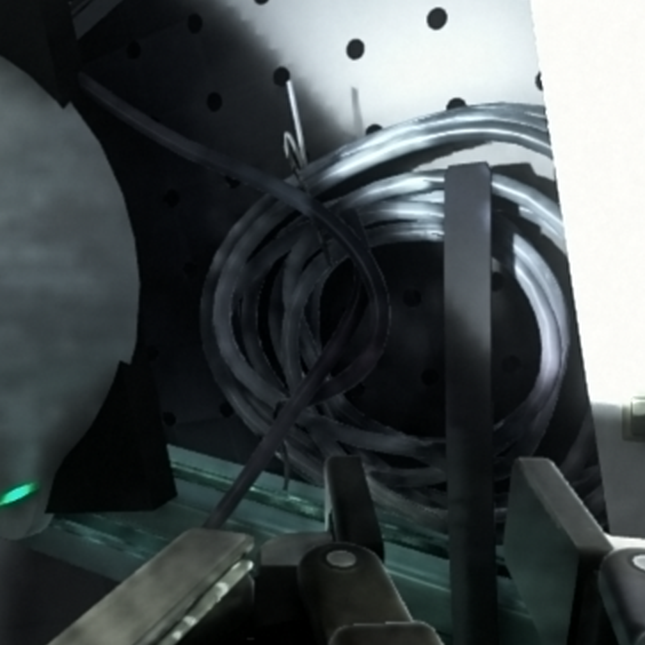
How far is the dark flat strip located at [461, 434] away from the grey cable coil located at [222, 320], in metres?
It's about 0.082 m.
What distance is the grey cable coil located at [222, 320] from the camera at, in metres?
0.277 m from the camera.
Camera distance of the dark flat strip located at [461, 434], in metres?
I'd estimate 0.243 m.
